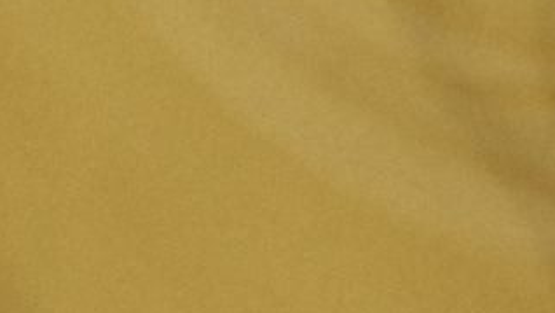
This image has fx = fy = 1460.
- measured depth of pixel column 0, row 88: 13.5 cm.
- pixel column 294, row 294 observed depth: 14.7 cm.
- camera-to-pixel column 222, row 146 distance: 14.3 cm.
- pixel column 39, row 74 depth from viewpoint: 13.6 cm.
